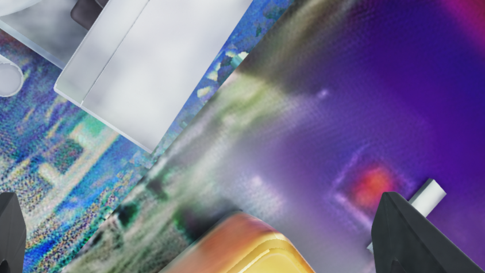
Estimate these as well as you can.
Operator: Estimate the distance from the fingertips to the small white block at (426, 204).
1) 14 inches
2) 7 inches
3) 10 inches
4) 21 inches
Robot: 3)
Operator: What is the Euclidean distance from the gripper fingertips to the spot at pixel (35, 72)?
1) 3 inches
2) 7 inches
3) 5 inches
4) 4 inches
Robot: 2)
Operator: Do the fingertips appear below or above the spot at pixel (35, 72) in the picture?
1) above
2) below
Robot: 2)
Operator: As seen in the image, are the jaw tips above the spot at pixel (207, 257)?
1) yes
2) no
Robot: 1)
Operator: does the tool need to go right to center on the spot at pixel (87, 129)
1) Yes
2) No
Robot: 2)
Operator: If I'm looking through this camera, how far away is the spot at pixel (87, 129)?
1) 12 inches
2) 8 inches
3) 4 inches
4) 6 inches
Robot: 1)
